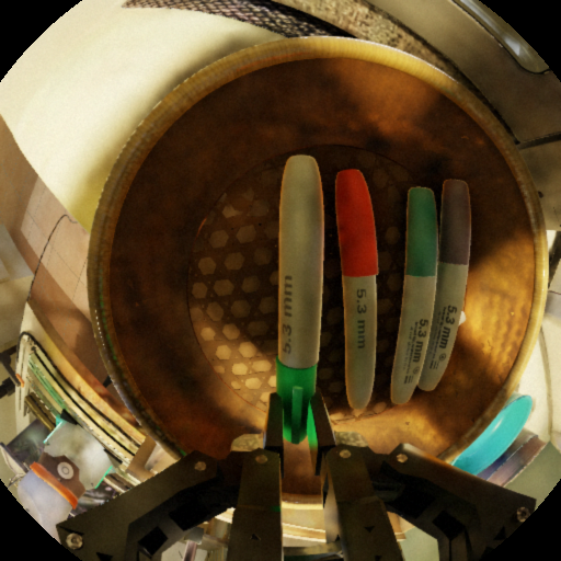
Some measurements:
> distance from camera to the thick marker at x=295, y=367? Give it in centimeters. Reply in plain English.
The thick marker at x=295, y=367 sits 9.2 cm from the camera.
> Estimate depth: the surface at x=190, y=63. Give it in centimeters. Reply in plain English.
The surface at x=190, y=63 appears at a camera distance of 10.4 cm.
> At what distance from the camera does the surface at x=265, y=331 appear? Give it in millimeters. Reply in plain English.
The surface at x=265, y=331 appears at a camera distance of 131 mm.
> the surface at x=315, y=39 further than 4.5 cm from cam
Yes
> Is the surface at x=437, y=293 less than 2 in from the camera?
No
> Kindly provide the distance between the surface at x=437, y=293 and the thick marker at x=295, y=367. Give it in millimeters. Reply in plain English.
Between the surface at x=437, y=293 and the thick marker at x=295, y=367, the distance is 91 mm.
